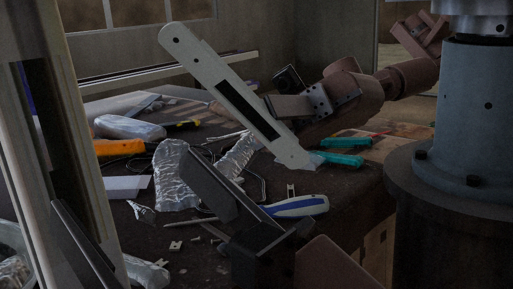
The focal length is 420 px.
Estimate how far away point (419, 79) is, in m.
0.741
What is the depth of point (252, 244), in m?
0.182
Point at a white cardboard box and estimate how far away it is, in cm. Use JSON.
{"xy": [117, 191], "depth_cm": 74.7}
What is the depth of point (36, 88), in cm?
31.5
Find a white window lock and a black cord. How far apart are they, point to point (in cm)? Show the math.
White window lock: at (253, 113), depth ≈ 40.6 cm
Black cord: at (139, 158), depth ≈ 91.2 cm
Gap in the image plane ≈ 26.1 cm
Depth gap = 91.2 - 40.6 = 50.6 cm
Straight-line distance = sqrt(gap in the image plane^2 + depth gap^2) = sqrt(26.1^2 + 50.6^2) = 56.9 cm
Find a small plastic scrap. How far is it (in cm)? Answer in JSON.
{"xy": [146, 212], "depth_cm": 68.4}
